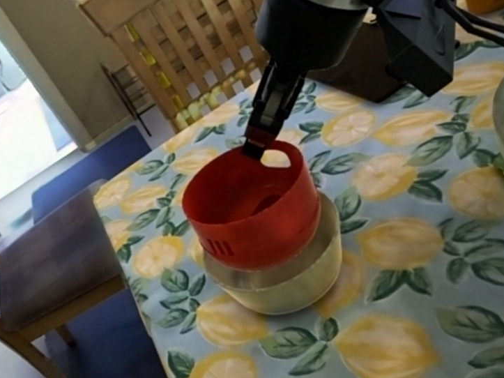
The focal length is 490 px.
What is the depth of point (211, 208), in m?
0.520
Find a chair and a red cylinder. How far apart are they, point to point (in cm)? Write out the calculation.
Chair: at (54, 291), depth: about 124.7 cm
Red cylinder: at (252, 196), depth: about 52.0 cm
Offset in the image plane: about 43.5 cm
Depth offset = 124.7 - 52.0 = 72.7 cm
Straight-line distance = sqrt(offset in the image plane^2 + depth offset^2) = sqrt(43.5^2 + 72.7^2) = 84.7 cm
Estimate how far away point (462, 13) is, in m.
0.323
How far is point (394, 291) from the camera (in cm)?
46.4
